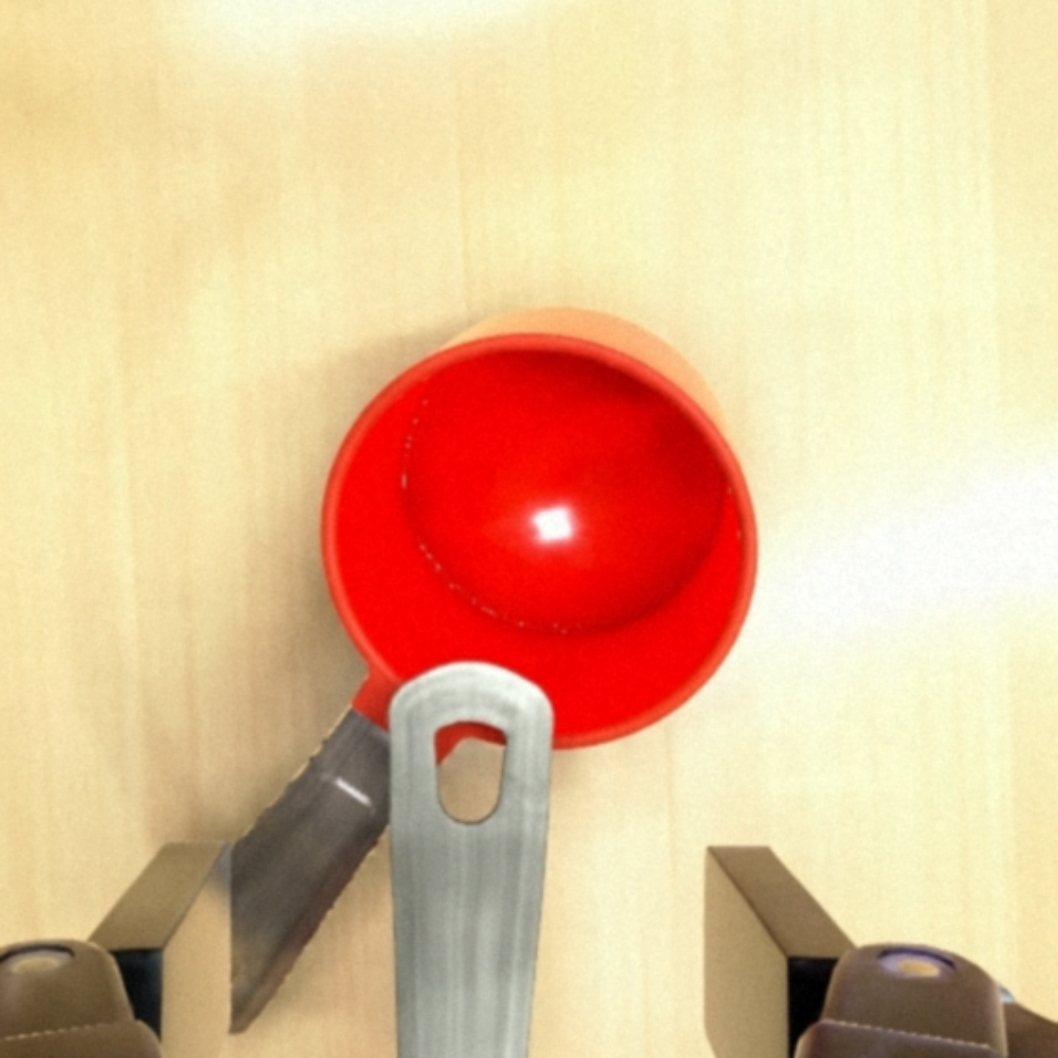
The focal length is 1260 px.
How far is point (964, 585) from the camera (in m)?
0.192
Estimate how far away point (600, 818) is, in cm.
19.4
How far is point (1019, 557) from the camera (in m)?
0.191
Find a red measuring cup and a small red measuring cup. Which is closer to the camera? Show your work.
Red measuring cup: pixel (443, 960), depth ~ 15.2 cm
Small red measuring cup: pixel (483, 544), depth ~ 18.7 cm
Compare the depths: 15.2 < 18.7
Answer: red measuring cup
